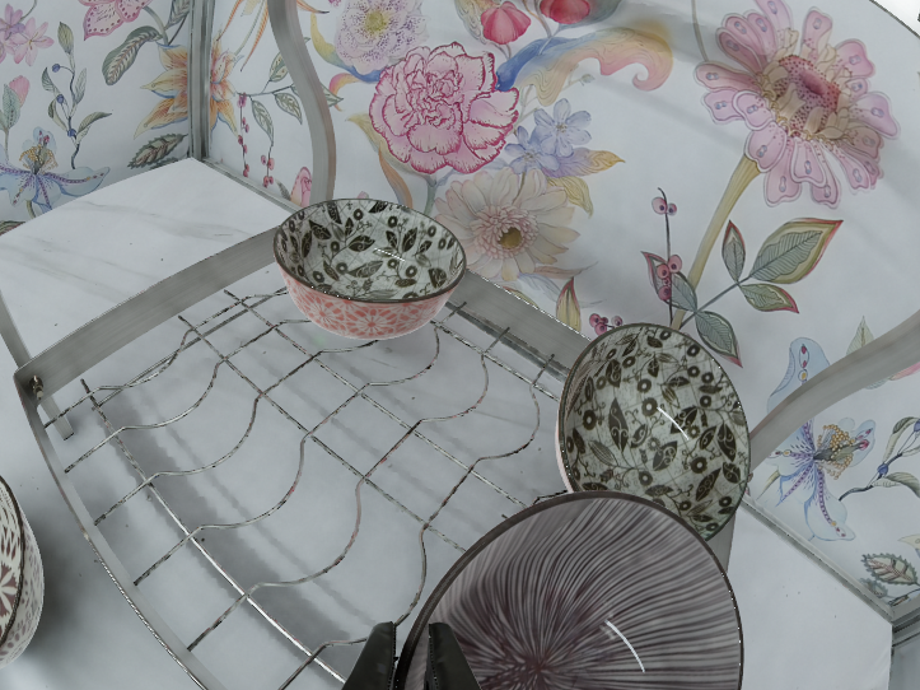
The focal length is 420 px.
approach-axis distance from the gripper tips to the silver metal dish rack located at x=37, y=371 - 0.097 meters
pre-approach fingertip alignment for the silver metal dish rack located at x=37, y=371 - Left 0.221 meters and up 0.036 meters
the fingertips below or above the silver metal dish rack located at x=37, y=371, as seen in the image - Below
